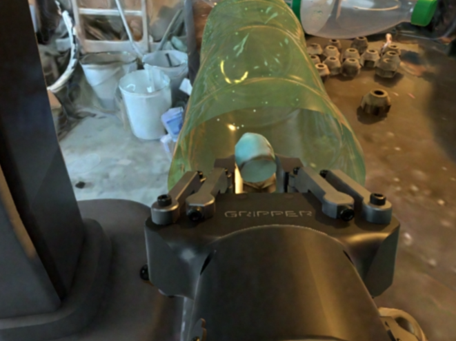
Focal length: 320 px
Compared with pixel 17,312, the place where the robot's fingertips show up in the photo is higher.
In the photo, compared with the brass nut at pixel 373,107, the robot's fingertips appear lower.
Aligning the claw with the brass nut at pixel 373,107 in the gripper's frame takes 11.9 cm right and 2.2 cm up.
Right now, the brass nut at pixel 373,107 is 15.2 cm from the gripper tips.
